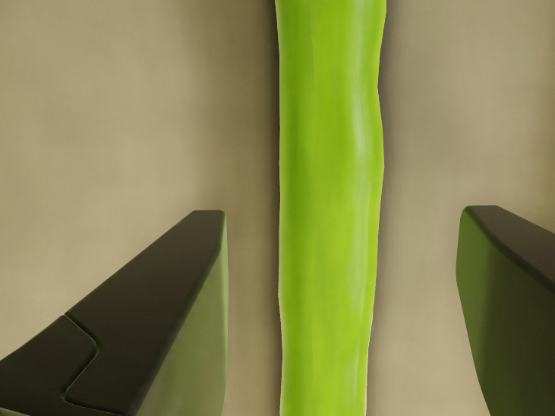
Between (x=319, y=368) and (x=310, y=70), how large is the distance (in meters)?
0.050

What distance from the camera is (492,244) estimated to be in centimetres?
9.6

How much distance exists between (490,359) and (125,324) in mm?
44

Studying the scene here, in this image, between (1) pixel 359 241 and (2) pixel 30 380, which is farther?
(1) pixel 359 241

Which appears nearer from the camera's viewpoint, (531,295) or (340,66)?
(531,295)

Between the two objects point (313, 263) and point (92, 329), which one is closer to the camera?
point (92, 329)

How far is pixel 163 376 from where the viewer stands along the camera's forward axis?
6.9 cm

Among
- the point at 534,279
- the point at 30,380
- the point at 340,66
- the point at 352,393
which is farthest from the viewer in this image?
the point at 352,393

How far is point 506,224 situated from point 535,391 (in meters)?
0.020

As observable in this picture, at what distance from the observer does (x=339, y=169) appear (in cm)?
13.4

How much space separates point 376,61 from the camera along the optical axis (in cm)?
13.2

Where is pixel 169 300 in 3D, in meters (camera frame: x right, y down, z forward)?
(-0.010, 0.008, 0.080)

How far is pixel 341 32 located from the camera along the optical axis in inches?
4.95

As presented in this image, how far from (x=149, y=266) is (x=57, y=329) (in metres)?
0.016

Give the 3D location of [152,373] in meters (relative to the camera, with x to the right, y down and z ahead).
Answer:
(-0.009, 0.012, 0.067)

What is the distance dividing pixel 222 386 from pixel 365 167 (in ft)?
0.157

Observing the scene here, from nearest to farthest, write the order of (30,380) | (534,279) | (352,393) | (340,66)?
(30,380) → (534,279) → (340,66) → (352,393)

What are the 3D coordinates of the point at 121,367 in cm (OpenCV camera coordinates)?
(-1.2, 1.2, 6.7)

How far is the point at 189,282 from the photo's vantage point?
8.4cm

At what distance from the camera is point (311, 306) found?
0.144 metres

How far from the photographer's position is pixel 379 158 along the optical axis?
137mm

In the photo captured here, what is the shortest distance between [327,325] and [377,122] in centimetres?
3.4

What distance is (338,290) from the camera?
0.467ft
